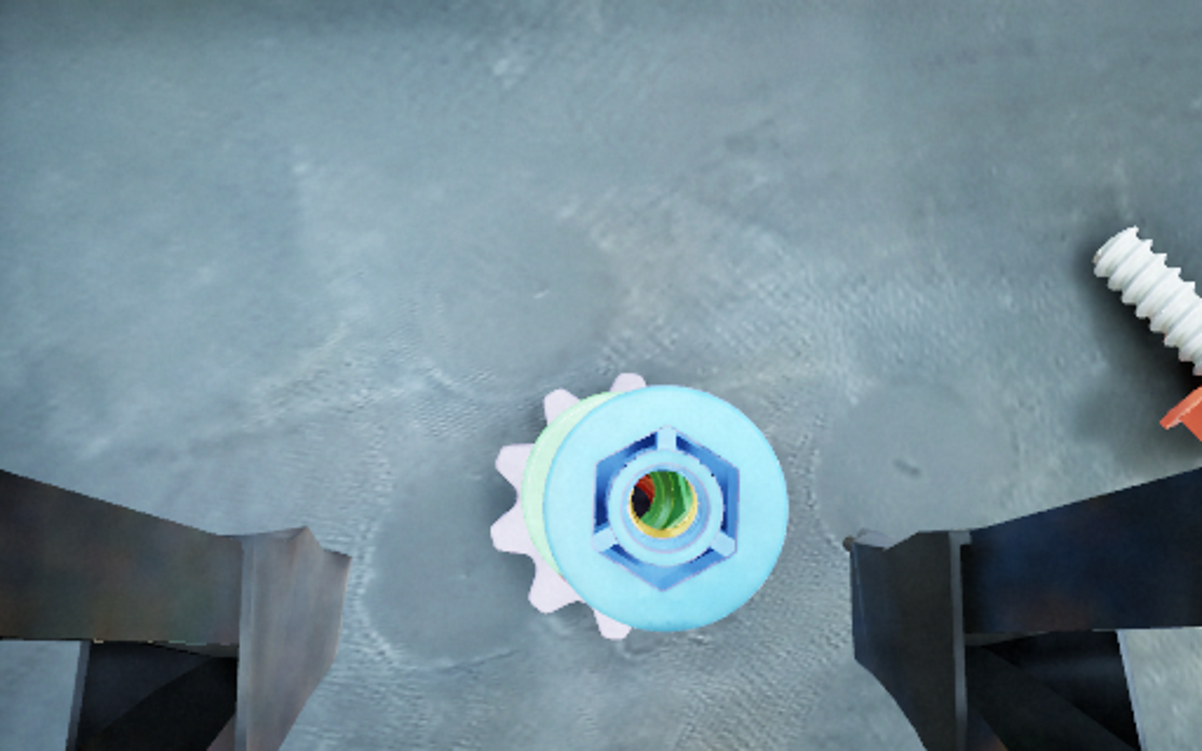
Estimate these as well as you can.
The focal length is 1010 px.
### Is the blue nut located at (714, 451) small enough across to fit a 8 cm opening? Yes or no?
yes

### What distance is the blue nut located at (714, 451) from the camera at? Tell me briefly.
The distance from the camera to the blue nut located at (714, 451) is 14.3 cm.

